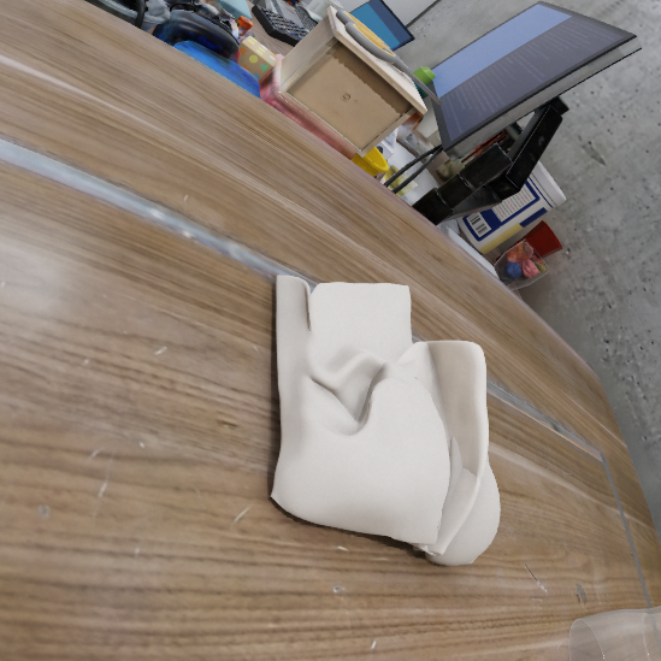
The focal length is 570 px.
Q1. If you measured straight from the spot at column 585, row 220 to the clear cup at column 641, row 644 with a ruler, what would you get? Tell me briefly.
A1. 106.5 cm or so.

Q2. Which is nearest the camera out of the wooden box at column 329, row 58 and the spot at column 585, row 220? Answer in a sentence.
A2. The wooden box at column 329, row 58 is nearer the lens.

Q3. farther from camera: the beige cloth at column 350, row 370 or the clear cup at column 641, row 644? Answer in a sentence.
A3. The clear cup is further.

Q4. For the spot at column 304, row 269 and the spot at column 340, row 319, whose distance to the camera is larger? Tell me briefly.
A4. Looks like the spot at column 304, row 269.

